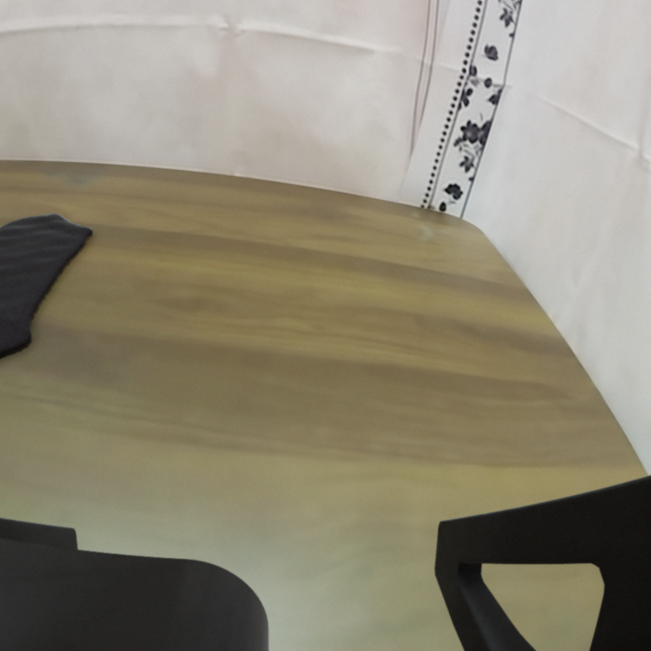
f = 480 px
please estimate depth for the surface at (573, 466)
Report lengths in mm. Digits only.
251
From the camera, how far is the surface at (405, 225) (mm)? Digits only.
504
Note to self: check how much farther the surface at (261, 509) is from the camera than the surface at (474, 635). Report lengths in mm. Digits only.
110
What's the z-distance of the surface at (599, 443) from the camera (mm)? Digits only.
274
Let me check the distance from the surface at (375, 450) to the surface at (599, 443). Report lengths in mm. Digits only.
164
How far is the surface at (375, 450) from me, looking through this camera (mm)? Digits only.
231
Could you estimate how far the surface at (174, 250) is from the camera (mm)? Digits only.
352
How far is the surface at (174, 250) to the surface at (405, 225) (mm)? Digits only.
259
